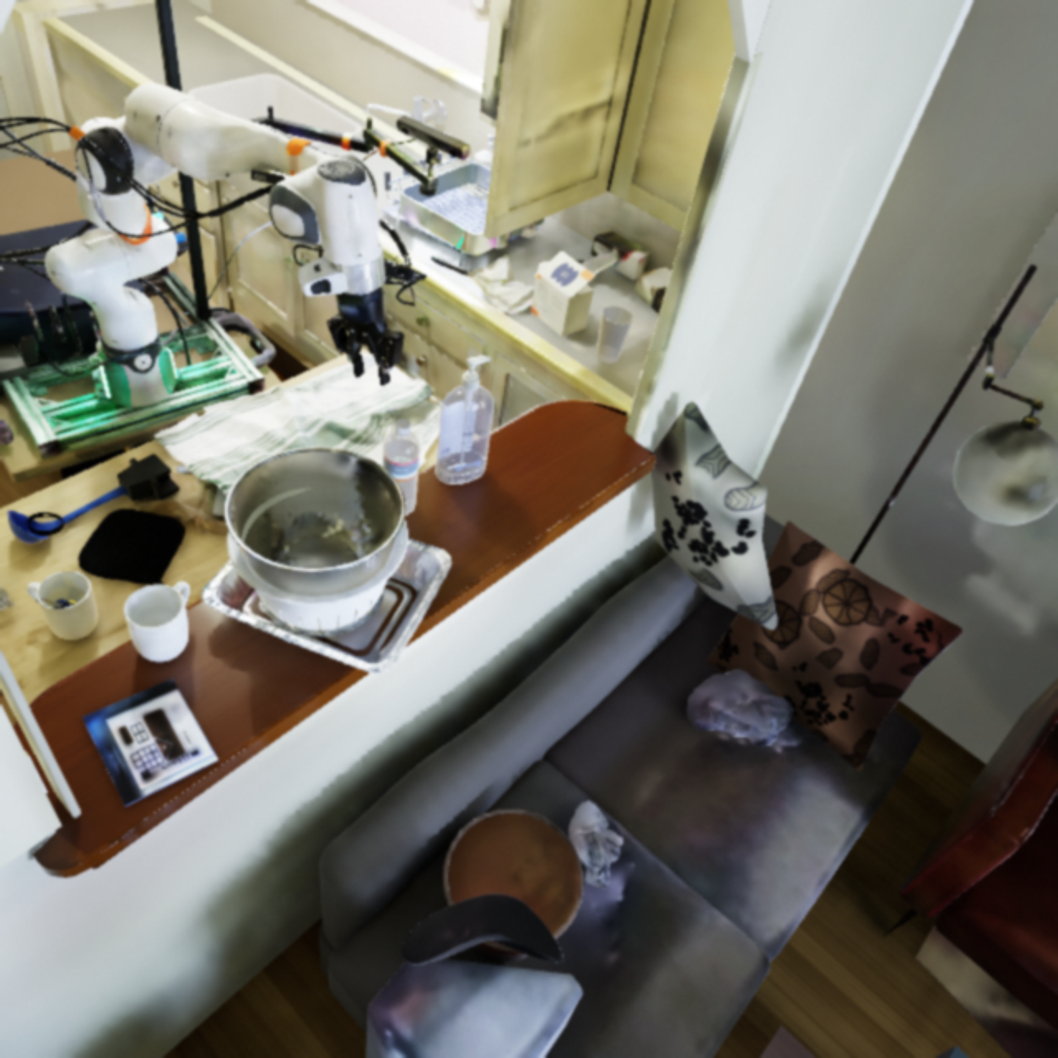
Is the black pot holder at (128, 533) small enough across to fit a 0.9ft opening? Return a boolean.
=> True
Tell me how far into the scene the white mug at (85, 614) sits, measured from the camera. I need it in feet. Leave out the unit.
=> 5.0
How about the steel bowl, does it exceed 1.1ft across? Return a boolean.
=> False
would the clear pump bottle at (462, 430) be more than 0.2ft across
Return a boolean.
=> True
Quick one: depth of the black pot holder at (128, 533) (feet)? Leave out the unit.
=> 5.7
